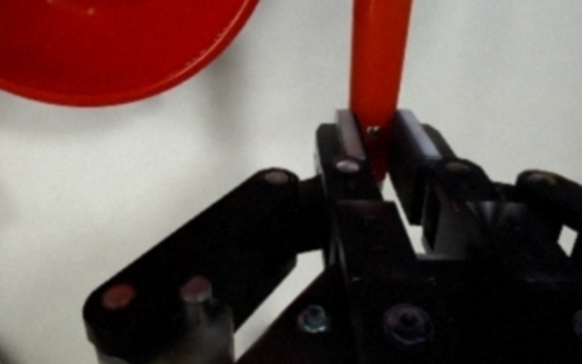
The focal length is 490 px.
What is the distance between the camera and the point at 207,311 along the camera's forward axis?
87mm

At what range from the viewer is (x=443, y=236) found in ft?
0.384

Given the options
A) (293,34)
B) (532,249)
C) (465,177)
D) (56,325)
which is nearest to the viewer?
(532,249)

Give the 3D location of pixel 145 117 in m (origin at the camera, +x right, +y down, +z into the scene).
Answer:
(-0.081, -0.036, 0.259)

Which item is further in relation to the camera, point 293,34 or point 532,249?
point 293,34

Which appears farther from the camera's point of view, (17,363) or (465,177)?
(17,363)

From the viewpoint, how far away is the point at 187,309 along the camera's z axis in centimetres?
8.5

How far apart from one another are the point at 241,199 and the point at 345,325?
0.040 m

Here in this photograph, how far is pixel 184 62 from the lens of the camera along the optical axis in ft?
0.618

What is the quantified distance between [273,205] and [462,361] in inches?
1.88

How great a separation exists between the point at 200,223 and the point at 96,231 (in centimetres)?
22.0

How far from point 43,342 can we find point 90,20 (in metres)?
0.235

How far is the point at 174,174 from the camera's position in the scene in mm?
278

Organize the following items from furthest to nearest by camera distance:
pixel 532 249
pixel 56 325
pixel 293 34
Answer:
pixel 56 325, pixel 293 34, pixel 532 249

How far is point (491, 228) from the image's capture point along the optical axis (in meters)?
0.095

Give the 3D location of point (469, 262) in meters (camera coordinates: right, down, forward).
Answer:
(0.033, 0.014, 0.096)

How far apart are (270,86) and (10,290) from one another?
8.67 inches

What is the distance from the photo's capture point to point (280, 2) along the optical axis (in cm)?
23.1

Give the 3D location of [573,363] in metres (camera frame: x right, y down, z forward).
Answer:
(0.036, 0.023, 0.069)

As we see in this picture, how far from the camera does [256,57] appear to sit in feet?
0.802

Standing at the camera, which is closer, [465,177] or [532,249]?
[532,249]

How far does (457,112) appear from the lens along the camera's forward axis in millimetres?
264

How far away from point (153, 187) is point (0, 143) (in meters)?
0.089
